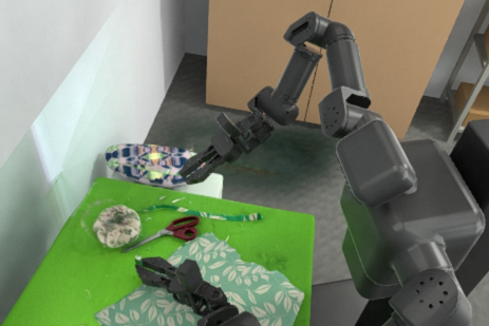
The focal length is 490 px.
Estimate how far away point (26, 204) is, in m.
1.503
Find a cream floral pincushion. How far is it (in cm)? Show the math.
Location: (127, 227)
Edges: (94, 232), (139, 219)
Apparent size = √((139 - 94)² + (232 - 219)²) = 47 px
True size ≈ 12.5 cm
Distance from the camera = focal length × true size / apparent size = 490 × 12.5 / 47 = 130.3 cm
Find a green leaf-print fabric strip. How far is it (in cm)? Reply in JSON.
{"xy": [237, 218], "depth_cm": 148.4}
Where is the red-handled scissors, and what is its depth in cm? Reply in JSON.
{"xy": [170, 230], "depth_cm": 141.6}
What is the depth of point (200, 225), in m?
1.454
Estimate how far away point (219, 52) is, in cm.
263.9
